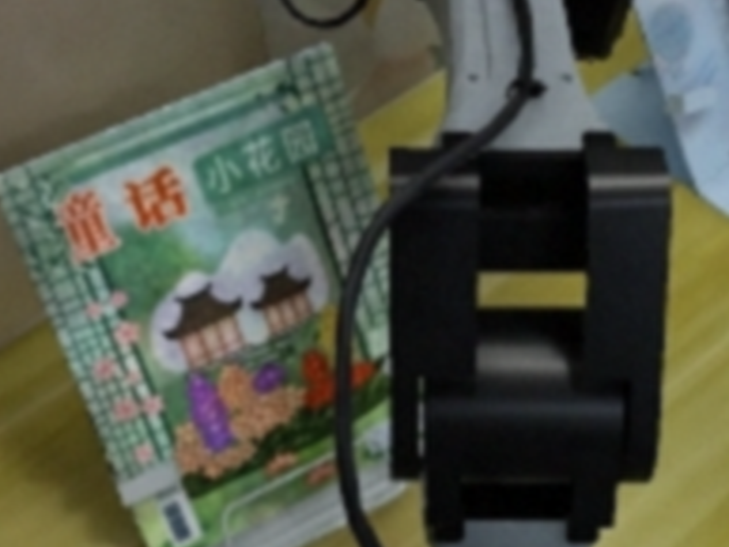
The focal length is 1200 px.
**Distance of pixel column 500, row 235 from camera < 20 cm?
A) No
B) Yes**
A) No

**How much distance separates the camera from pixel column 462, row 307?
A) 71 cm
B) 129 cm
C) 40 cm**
C) 40 cm

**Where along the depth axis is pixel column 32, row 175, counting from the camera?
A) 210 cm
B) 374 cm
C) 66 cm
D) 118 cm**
C) 66 cm

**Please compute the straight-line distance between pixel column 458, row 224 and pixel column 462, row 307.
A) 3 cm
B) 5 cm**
A) 3 cm

